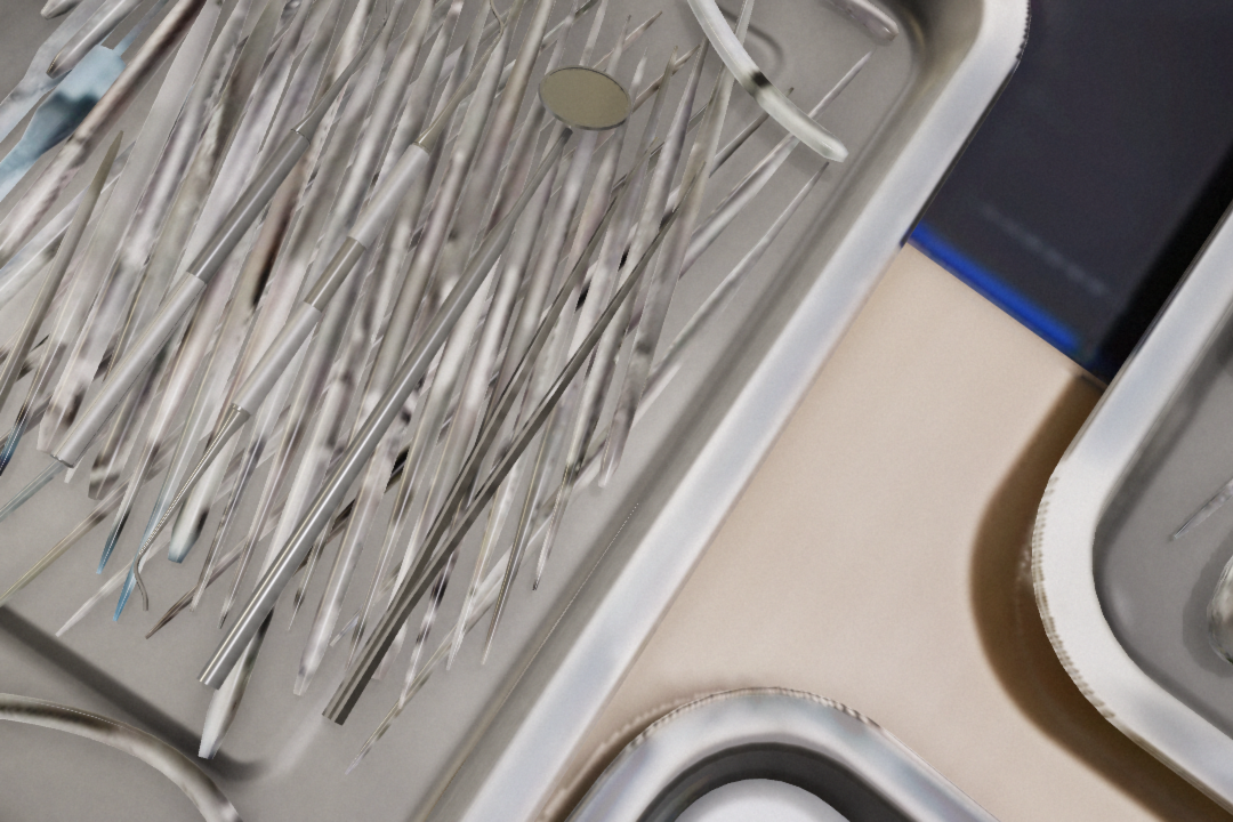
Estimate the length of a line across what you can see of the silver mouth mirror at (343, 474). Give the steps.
Physical span: about 14.5 cm
Opposite edges: (206, 684), (571, 130)
Span in pixels = sqrt((571 - 206)^2 + (684 - 130)^2) = 663 px
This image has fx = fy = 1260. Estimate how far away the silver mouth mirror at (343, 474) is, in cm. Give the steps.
Distance = focal length * physical span / span in pixels = 1260 * 14.5 / 663 = 27.6 cm
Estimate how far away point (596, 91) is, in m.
0.30
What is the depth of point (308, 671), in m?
0.26
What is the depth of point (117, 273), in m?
0.28
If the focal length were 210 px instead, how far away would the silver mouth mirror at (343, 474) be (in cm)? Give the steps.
Distance = focal length * physical span / span in pixels = 210 * 14.5 / 663 = 4.6 cm
